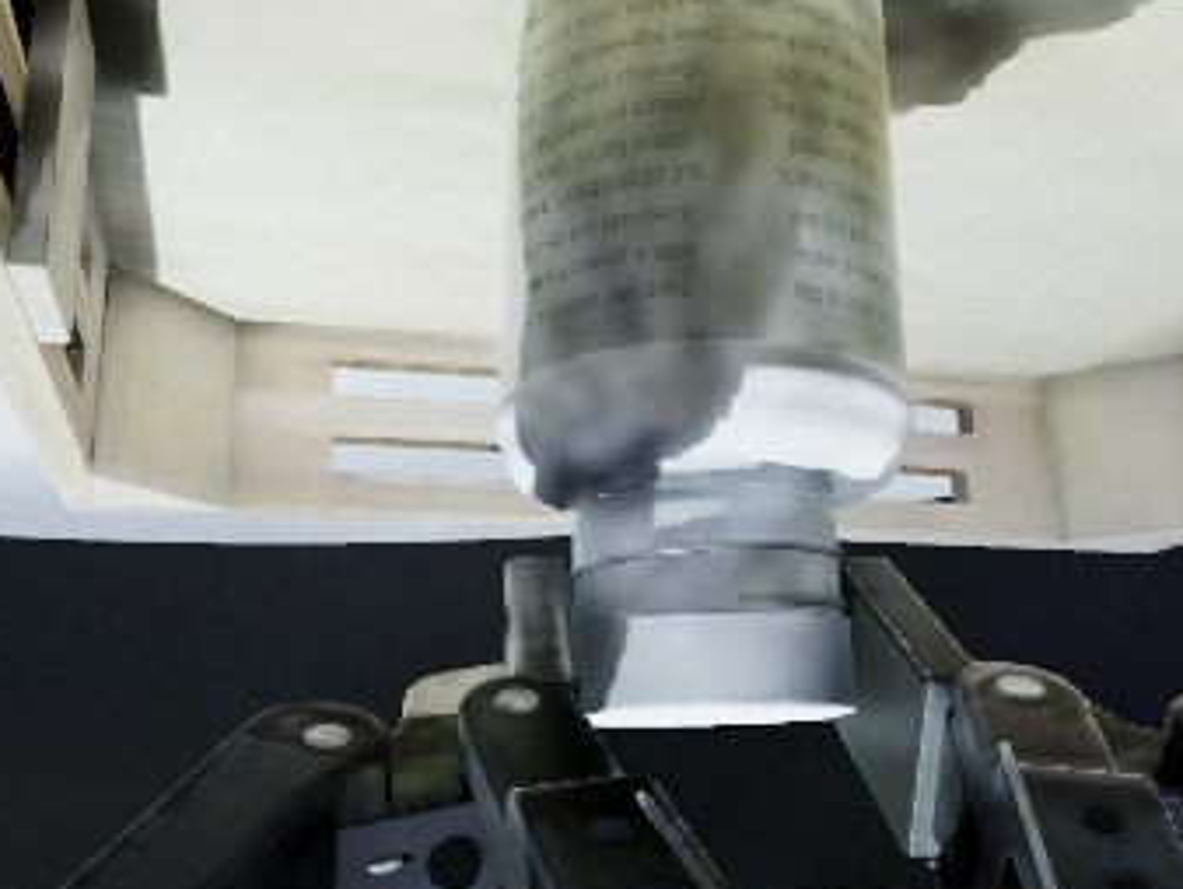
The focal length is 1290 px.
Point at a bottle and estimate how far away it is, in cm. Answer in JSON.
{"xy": [698, 253], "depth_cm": 15.3}
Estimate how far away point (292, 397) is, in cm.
31.7
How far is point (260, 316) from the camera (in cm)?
31.8
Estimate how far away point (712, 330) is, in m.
0.151
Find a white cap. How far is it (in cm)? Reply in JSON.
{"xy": [670, 666], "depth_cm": 14.8}
